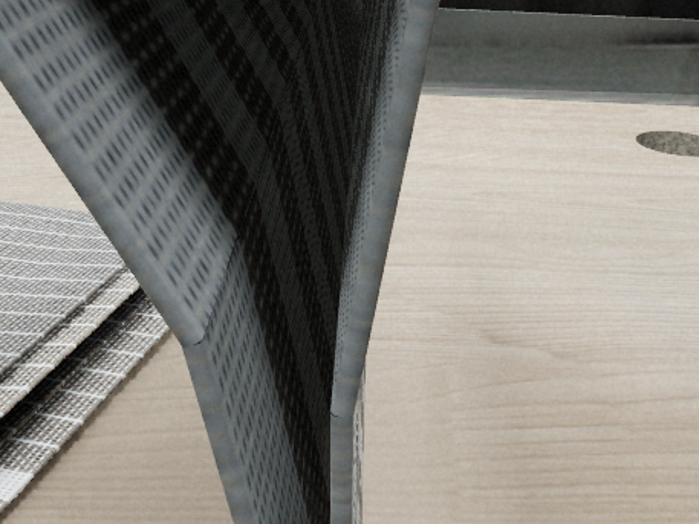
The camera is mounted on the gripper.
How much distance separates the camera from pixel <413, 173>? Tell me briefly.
Maybe 477 mm.

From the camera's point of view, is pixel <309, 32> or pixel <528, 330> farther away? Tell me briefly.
The more distant is pixel <528, 330>.

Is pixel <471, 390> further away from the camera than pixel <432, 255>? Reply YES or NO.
NO.

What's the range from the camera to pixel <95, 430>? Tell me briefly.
269 mm or so.

